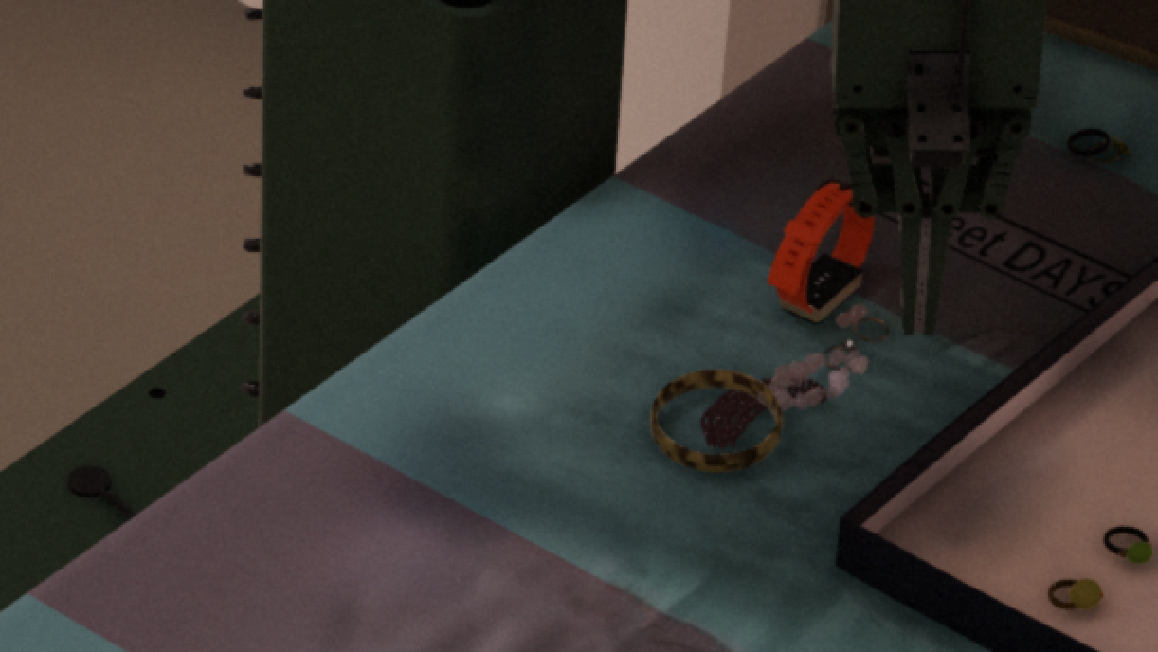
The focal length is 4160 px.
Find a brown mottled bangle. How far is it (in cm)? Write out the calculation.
Pixel: (679, 452)
Endpoints: (650, 420), (782, 420)
Size in the image = 782 - 650 = 132 px
Actual size ≈ 6.3 cm
Distance from the camera = focal length · actual size / size in the image = 4160 · 6.3 / 132 = 198.5 cm
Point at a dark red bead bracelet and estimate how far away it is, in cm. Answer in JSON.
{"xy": [724, 431], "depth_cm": 198.8}
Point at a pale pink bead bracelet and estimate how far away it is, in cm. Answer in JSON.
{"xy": [793, 376], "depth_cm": 201.5}
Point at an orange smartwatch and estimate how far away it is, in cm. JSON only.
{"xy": [814, 294], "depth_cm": 206.6}
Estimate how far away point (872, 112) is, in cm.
189.9
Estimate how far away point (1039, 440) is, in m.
1.995
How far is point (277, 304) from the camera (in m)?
2.259
